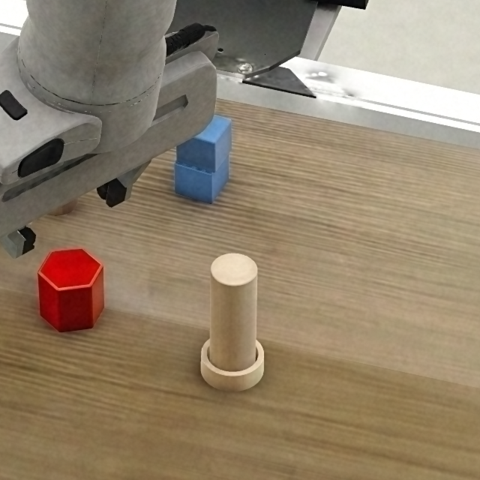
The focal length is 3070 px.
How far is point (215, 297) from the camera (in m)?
1.915
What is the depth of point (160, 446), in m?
1.922
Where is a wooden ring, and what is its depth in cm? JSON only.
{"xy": [252, 375], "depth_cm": 195.2}
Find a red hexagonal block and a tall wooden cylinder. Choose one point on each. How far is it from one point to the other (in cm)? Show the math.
Red hexagonal block: at (82, 291), depth ≈ 197.6 cm
Tall wooden cylinder: at (229, 268), depth ≈ 191.1 cm
Difference across the image ≈ 9.2 cm
Depth difference = 197.6 - 191.1 = 6.5 cm
Total distance = √(difference across the image² + depth difference²) = √(9.2² + 6.5²) = 11.3 cm
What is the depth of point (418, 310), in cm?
200.8
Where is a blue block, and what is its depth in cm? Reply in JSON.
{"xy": [206, 186], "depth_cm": 207.9}
